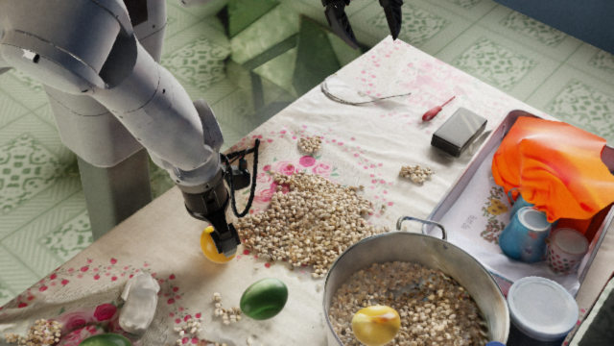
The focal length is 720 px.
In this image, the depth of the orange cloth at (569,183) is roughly 1.31 metres.
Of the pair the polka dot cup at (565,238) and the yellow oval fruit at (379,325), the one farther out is the polka dot cup.
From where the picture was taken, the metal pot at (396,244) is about 1.22 metres away.
